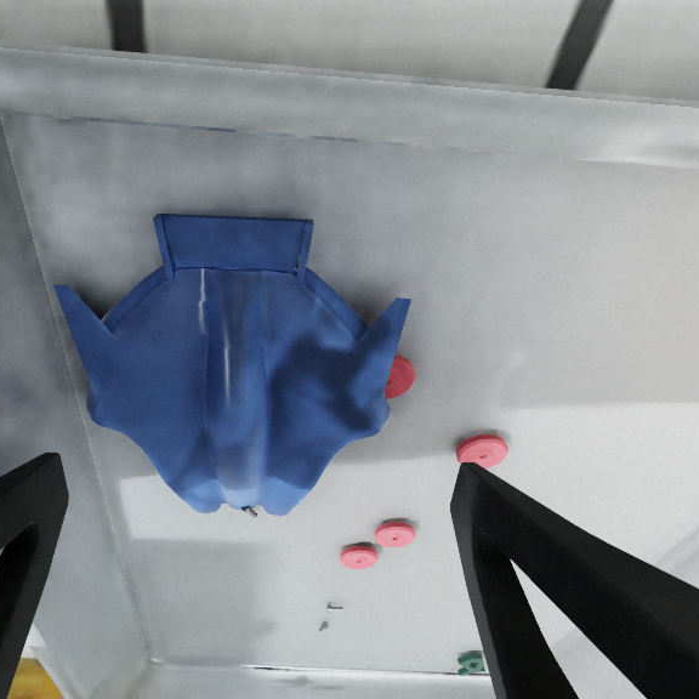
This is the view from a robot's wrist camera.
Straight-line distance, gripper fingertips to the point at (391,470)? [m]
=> 0.055 m
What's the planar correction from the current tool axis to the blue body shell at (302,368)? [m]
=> 0.009 m right, 0.022 m up
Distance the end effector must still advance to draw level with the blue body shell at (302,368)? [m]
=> 0.011 m
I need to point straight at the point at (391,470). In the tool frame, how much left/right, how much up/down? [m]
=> 0.038 m right, 0.025 m down
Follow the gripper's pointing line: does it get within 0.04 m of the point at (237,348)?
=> Yes
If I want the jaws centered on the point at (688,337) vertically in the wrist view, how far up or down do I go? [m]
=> 0.026 m up
